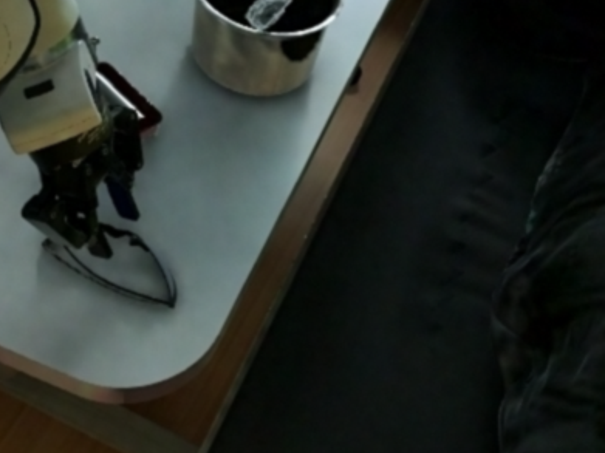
Could you estimate how far the crinkly wrapper seen at (265, 11) is from the camera in cm? Digits only.
Answer:
81.1
What distance is the spot at pixel (418, 452) from the camera at in cm? Digits only.
Answer:
93.6
What's the straight distance from the crinkly wrapper seen at (265, 11) over to the sunglasses seen at (138, 240) in cm? Digits only.
Answer:
27.0
How far into the scene is the sunglasses seen at (138, 240), counting from the camera in cm? Digits only.
Answer:
72.5
For the log: distance between the spot at pixel (300, 2) and the spot at pixel (581, 110) in cm? Digits only.
Answer:
51.1
